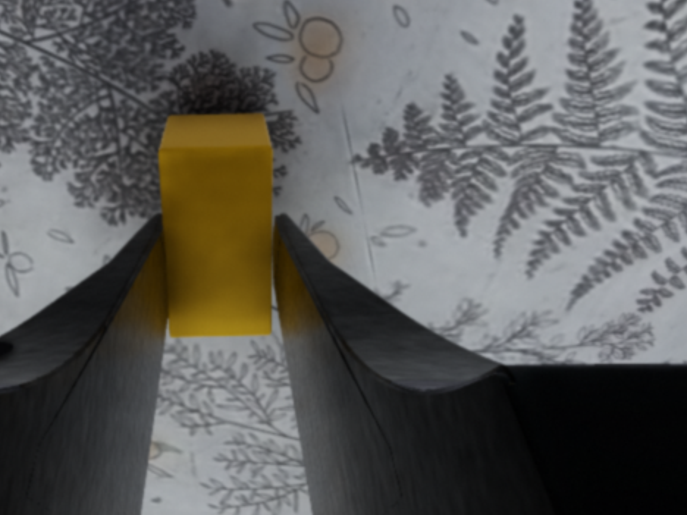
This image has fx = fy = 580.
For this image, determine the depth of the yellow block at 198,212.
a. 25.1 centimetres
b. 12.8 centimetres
b.
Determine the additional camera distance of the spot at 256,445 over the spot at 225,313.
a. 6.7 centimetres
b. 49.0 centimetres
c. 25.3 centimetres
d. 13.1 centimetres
a.
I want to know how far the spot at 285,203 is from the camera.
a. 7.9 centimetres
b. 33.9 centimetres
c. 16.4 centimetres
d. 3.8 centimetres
c.
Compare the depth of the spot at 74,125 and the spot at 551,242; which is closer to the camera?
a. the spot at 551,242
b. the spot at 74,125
b.
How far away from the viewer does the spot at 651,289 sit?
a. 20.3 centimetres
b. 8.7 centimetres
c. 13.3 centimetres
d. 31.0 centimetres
a.
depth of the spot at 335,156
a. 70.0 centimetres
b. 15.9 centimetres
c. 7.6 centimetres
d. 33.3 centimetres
b.
